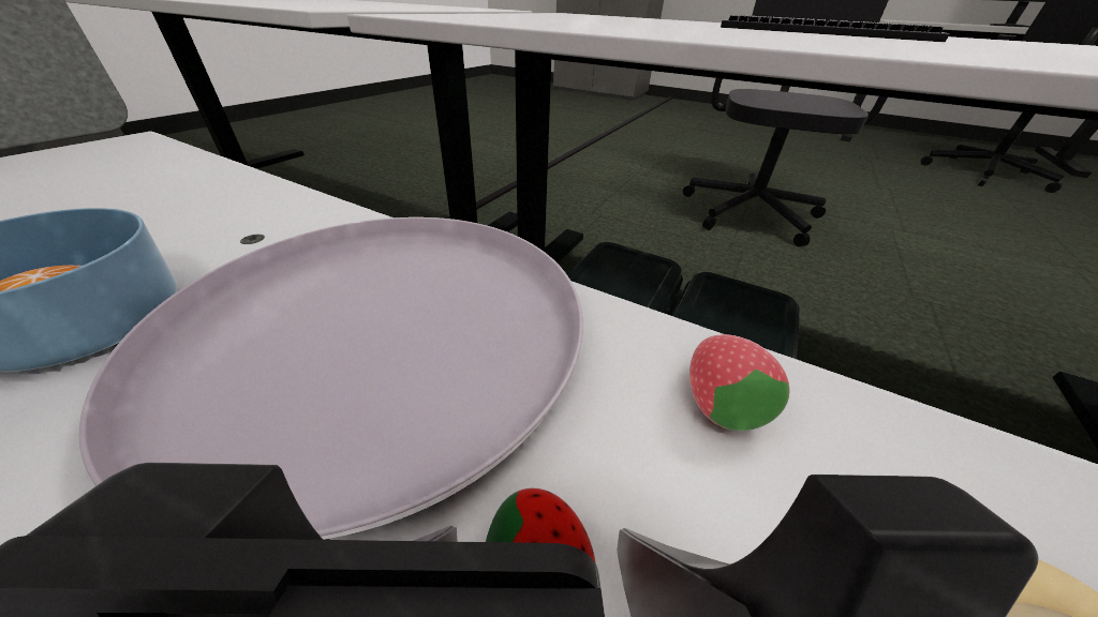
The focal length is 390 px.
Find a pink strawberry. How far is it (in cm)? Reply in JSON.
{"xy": [751, 401], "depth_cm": 18.8}
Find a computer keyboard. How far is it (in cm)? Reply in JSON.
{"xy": [820, 24], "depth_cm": 70.2}
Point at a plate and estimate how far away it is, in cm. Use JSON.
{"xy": [398, 382], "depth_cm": 22.6}
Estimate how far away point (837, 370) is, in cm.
105.6
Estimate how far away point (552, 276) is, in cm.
30.1
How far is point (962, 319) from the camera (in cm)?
125.2
